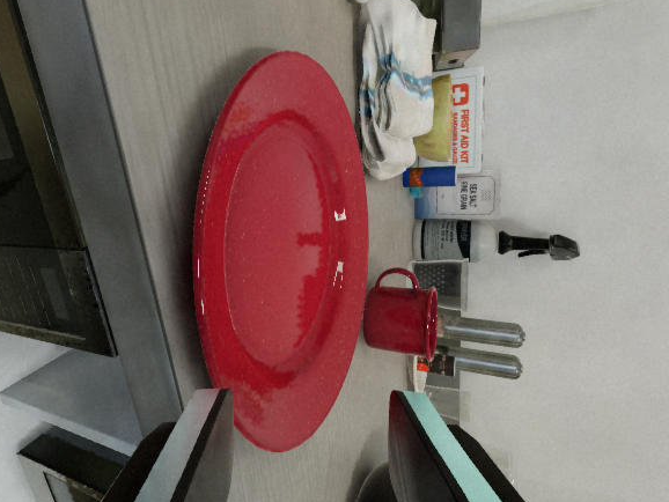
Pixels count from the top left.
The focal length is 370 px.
* **sideways move to the white cloth at x=404, y=19:** 110 millimetres to the right
* **Vertical TCP aim correction toward the white cloth at x=404, y=19 (wrist cam):** up
* **the folded towel at x=390, y=155 fingertip range:** 356 millimetres
* **pre-approach end effector alignment for the red plate at x=264, y=178:** 24 millimetres to the left and 66 millimetres up
